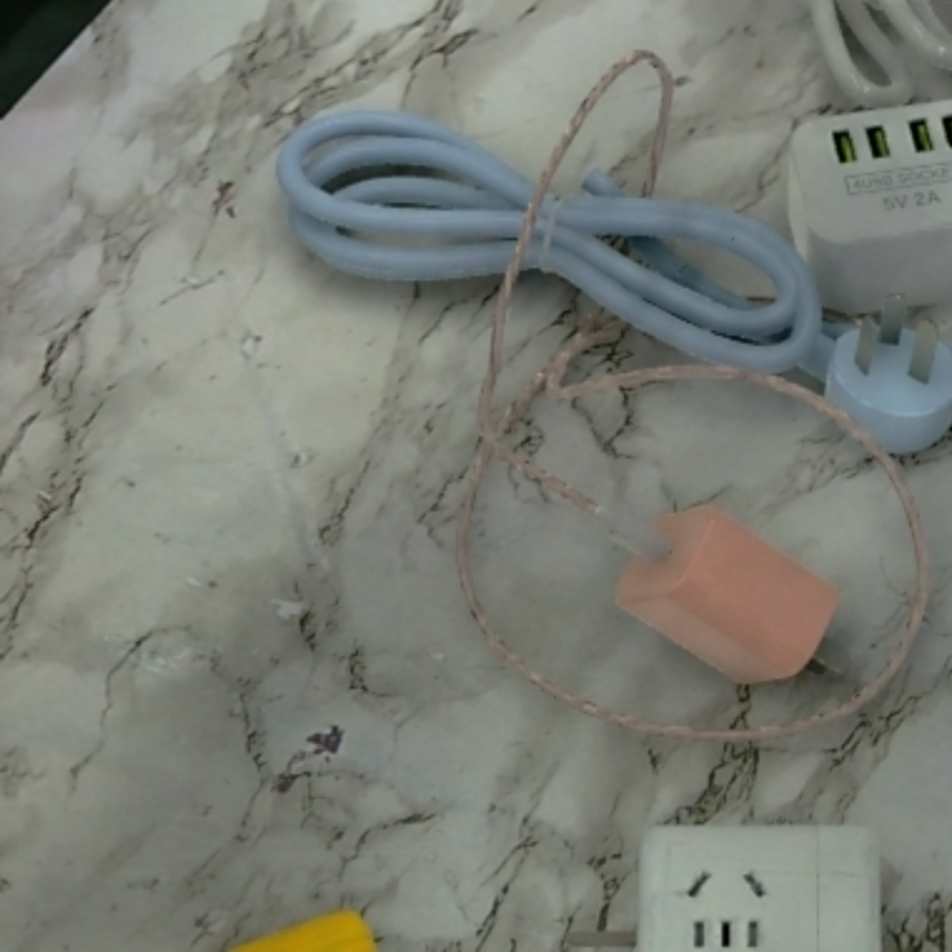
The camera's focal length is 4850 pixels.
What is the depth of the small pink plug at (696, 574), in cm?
129.0
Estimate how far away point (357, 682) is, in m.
1.29
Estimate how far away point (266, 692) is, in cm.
128.5
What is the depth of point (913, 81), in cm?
141.4
